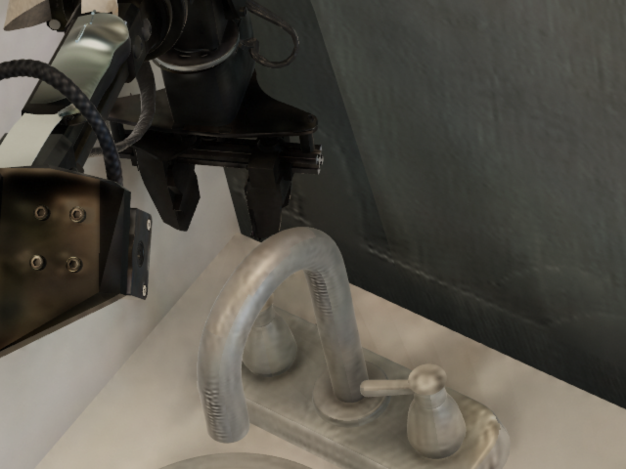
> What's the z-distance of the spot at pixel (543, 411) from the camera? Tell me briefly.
Around 1.162m.
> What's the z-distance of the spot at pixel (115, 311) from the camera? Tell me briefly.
Around 1.192m.
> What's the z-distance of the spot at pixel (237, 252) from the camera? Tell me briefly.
Around 1.254m.
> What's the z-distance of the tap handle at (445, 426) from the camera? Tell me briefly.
Around 1.119m.
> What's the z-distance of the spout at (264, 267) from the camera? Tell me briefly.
Around 1.034m.
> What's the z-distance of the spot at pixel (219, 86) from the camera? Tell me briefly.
Around 1.053m.
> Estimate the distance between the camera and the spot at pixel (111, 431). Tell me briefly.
Depth: 1.192m.
